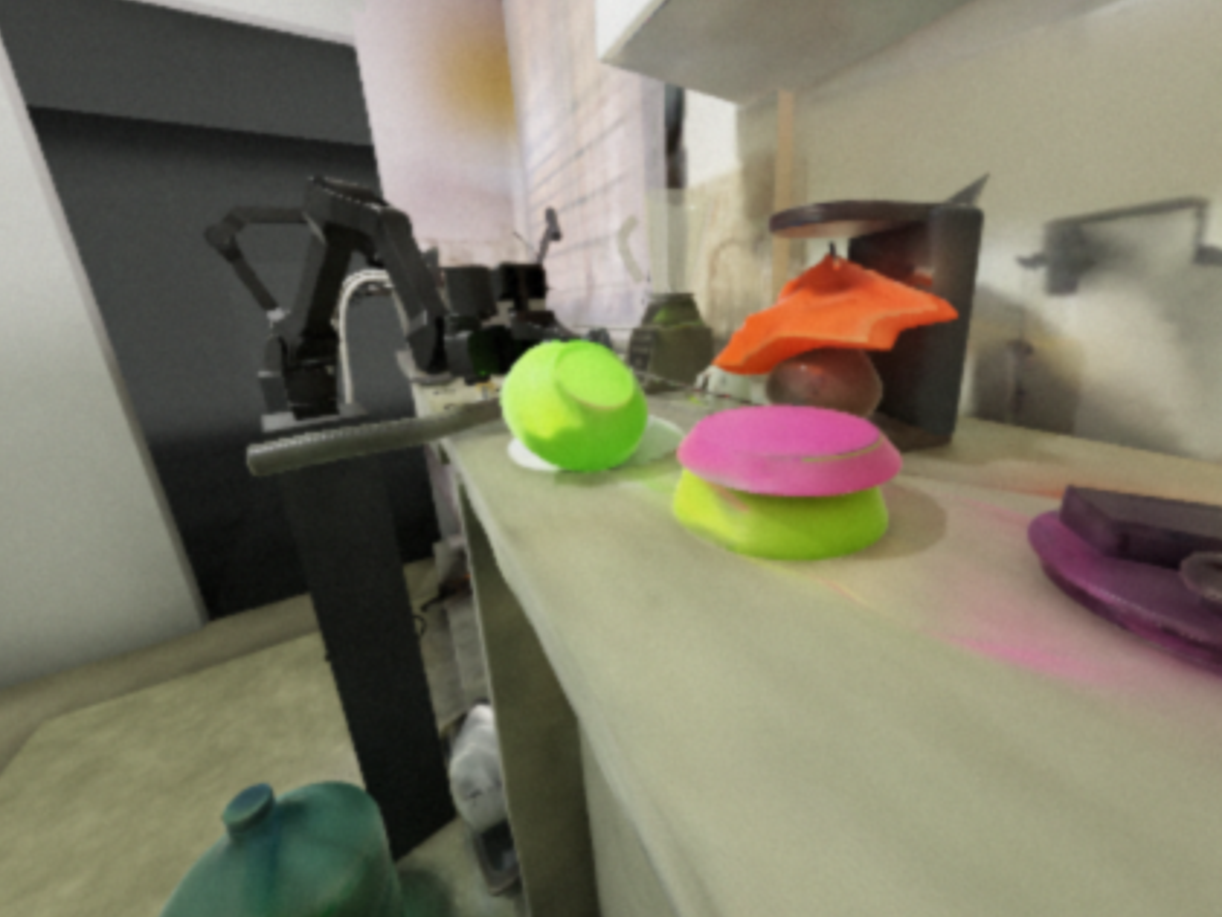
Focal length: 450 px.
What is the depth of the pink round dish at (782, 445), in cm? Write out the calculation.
Physical size ≈ 16.6 cm
Edges: (677, 451), (896, 451)
Apparent size = 896 - 677 = 219 px
Depth = focal length · physical size / apparent size = 450 · 16.6 / 219 = 34.1 cm
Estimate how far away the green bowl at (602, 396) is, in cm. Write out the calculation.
Physical size ≈ 14.5 cm
Edges: (502, 407), (647, 407)
Apparent size = 647 - 502 = 145 px
Depth = focal length · physical size / apparent size = 450 · 14.5 / 145 = 45.0 cm
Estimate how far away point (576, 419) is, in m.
0.424
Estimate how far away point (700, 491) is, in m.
0.344
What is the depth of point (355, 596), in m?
0.812
